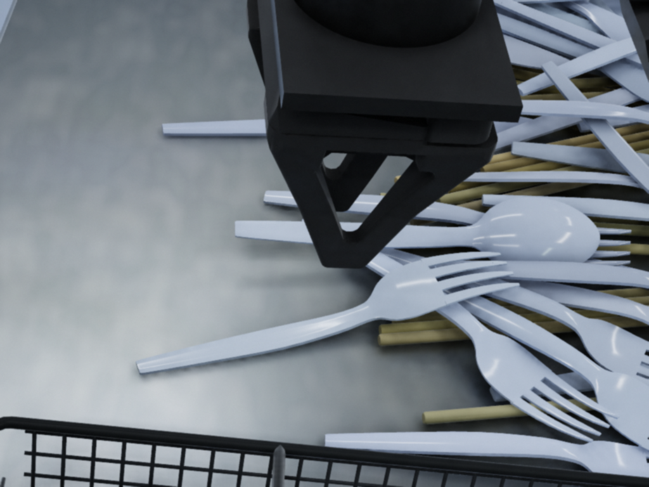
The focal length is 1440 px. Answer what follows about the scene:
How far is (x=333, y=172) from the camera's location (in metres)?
0.490

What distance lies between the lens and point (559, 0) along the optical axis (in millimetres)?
714

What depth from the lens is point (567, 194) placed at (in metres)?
0.645

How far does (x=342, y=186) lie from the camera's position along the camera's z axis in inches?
19.26

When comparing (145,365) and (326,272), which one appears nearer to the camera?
(145,365)

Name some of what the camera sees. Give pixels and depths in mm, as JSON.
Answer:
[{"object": "white plastic fork", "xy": [507, 356], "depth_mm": 561}, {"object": "black wire cutlery basket", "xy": [234, 446], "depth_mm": 465}, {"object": "white plastic utensil", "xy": [540, 175], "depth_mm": 624}]

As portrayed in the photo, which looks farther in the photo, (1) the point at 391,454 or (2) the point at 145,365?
(2) the point at 145,365

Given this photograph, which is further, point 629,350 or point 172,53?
point 172,53

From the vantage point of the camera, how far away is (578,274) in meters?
0.582

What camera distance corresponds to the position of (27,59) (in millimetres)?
660

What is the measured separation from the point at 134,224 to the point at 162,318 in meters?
0.052

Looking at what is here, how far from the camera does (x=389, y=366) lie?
0.560 meters

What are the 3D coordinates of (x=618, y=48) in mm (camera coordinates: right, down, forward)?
(139, -92, 681)

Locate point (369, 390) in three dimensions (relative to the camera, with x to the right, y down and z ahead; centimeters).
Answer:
(1.7, 5.6, 55.0)

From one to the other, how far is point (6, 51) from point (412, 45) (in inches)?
12.42

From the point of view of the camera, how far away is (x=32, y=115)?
633 millimetres

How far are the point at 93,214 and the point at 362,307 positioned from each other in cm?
12.0

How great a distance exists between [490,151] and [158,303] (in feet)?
0.630
